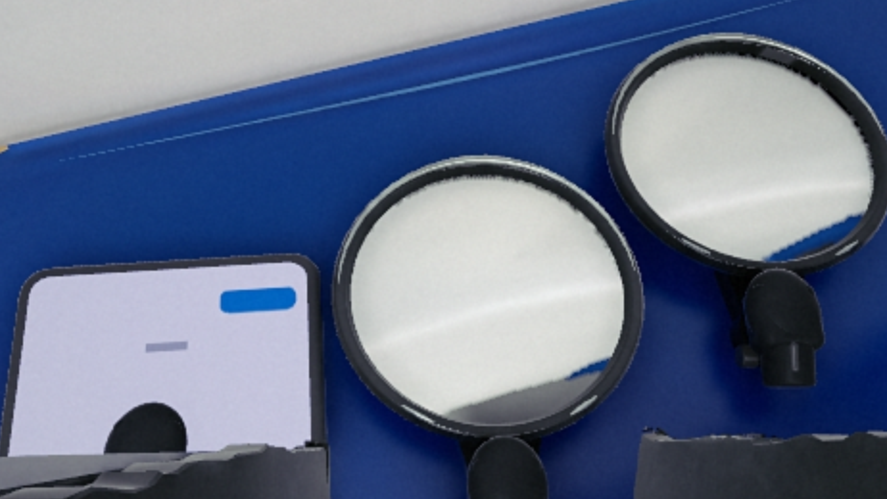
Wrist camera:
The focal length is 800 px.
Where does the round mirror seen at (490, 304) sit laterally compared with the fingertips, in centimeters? right by 1.2 centimeters
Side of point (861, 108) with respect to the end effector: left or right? right
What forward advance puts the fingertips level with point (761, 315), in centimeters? approx. 11.0 centimeters
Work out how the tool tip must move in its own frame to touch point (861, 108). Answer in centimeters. right by 12.2 centimeters; up by 4.4 centimeters; forward by 15.3 centimeters
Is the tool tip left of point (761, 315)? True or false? true
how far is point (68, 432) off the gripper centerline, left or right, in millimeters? left by 91 millimeters
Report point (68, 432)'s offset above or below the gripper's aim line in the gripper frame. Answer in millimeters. down by 33 millimeters
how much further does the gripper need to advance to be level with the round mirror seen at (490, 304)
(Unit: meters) approx. 0.115 meters
